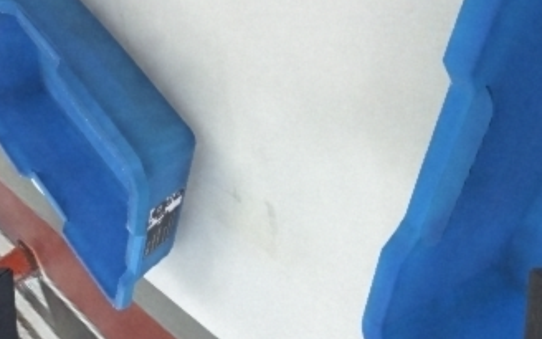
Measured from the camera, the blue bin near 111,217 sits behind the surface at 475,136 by 17.2 in.
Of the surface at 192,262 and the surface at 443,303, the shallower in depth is the surface at 443,303.
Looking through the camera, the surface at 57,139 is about 27.0 in away.
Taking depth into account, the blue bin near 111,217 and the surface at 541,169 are 18.9 in apart.
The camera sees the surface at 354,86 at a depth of 13.4 in.
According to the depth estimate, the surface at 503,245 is 11.7 in from the camera.
